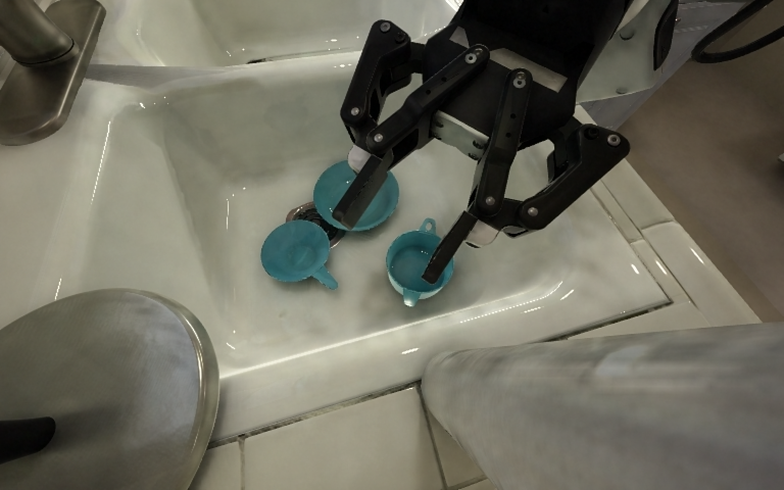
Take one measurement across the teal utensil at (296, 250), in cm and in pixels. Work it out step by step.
Actual size: about 9.9 cm
Edges: (262, 245), (327, 256)
Size in pixels = sqrt((327 - 262)^2 + (256 - 245)^2) = 66 px
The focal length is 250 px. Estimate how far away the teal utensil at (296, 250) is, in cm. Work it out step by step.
Depth = focal length * actual size / size in pixels = 250 * 9.9 / 66 = 37.5 cm
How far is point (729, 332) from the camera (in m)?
0.029
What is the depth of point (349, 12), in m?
0.608
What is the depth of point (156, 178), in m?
0.301
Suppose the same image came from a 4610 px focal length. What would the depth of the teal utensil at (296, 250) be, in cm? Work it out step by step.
Depth = focal length * actual size / size in pixels = 4610 * 9.9 / 66 = 691.5 cm
